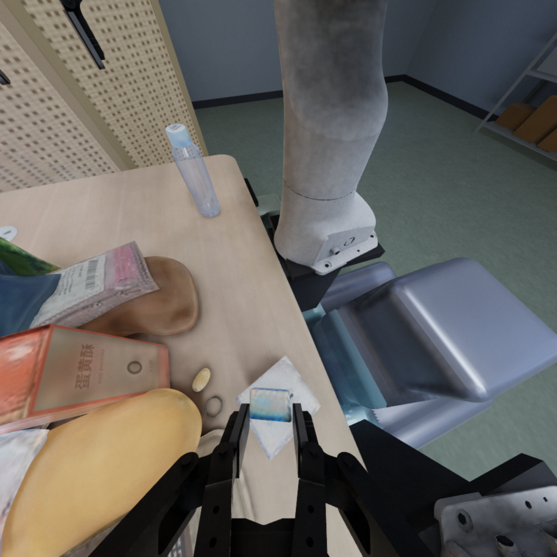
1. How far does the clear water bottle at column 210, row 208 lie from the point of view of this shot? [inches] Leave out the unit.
15.4
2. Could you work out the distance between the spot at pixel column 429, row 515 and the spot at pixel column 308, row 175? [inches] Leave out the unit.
16.3
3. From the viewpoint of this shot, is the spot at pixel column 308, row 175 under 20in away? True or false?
true
